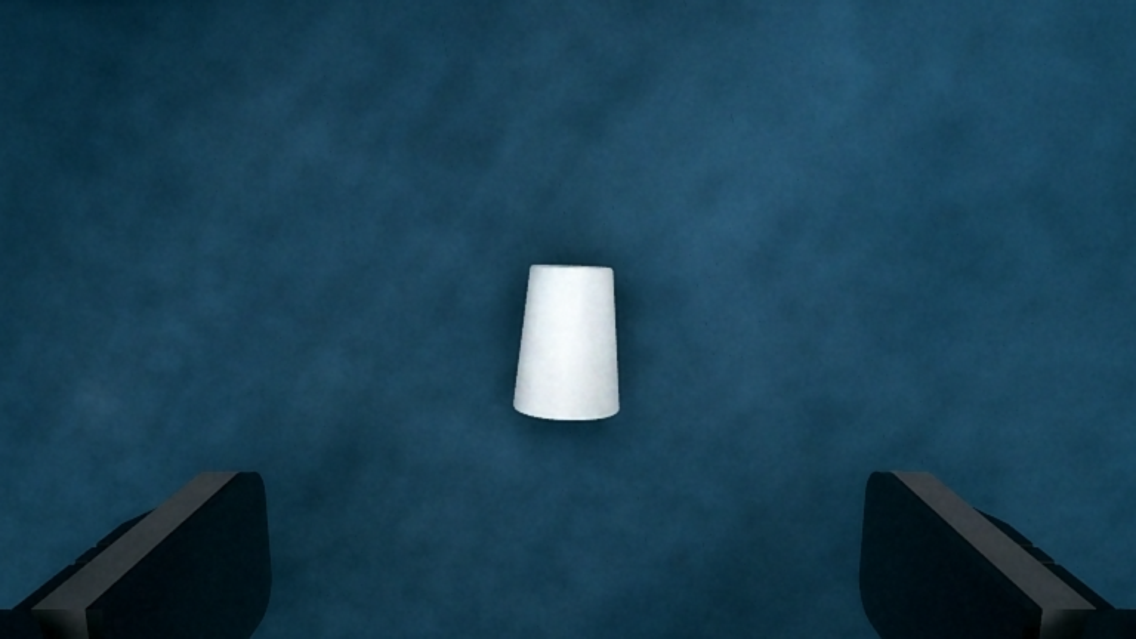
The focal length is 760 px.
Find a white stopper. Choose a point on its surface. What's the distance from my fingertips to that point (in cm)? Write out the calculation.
Where the fingertips would meet: pixel (565, 516), depth ~ 11.4 cm
White stopper: pixel (585, 354), depth ~ 13.4 cm
Forward = object depth - fingertip depth = 13.4 - 11.4 = 2.0 cm
Right of the fingertips ~ 0.3 cm
Down from the fingertips ~ -2.4 cm
Straight-line distance = sqrt(forward**2 + right**2 + down**2) = sqrt(2.0**2 + 0.3**2 + (-2.4)**2) = 3.1 cm
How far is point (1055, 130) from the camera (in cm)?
14.6
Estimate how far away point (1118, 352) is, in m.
0.155
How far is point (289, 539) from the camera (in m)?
0.158
